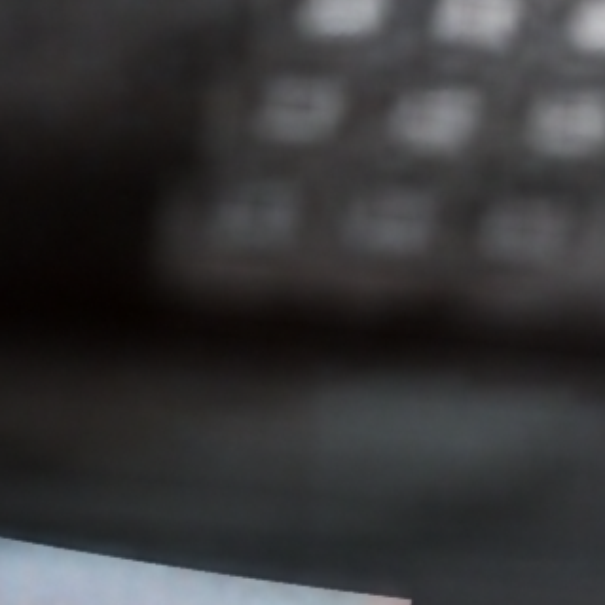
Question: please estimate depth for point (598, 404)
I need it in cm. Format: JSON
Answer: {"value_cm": 16.0}

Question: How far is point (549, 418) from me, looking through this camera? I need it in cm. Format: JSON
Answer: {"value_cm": 16.0}

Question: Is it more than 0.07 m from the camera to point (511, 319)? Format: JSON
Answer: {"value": true}

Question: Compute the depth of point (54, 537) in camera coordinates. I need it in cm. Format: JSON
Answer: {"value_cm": 15.7}

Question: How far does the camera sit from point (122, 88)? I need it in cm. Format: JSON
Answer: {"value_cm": 16.0}

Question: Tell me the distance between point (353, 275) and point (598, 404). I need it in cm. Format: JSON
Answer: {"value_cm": 2.6}

